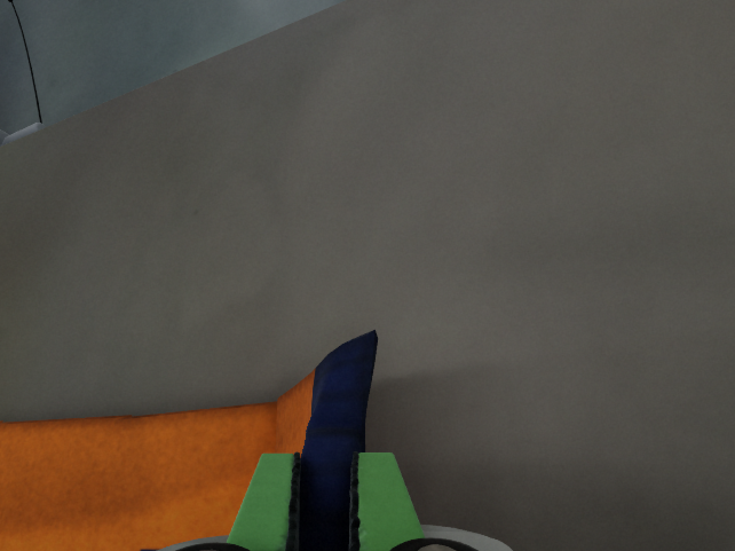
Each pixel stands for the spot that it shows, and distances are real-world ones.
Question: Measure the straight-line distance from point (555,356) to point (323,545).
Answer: 3.8 inches

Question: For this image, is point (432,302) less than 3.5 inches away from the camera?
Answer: no

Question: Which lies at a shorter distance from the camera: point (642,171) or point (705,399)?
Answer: point (705,399)

